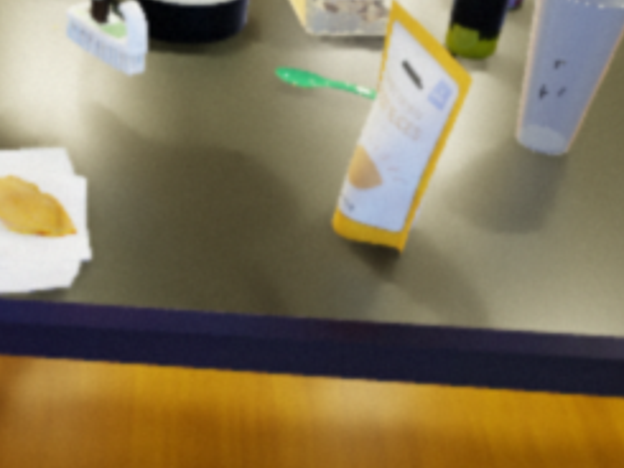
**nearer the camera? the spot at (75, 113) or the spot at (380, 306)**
The spot at (380, 306).

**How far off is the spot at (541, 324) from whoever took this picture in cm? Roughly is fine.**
93 centimetres.

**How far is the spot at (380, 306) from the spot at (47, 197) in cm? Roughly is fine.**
30 centimetres.

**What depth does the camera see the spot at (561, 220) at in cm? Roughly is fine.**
106 centimetres.

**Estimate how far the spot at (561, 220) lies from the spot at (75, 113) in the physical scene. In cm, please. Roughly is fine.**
47 centimetres.

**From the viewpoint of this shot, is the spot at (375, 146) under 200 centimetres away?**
Yes.

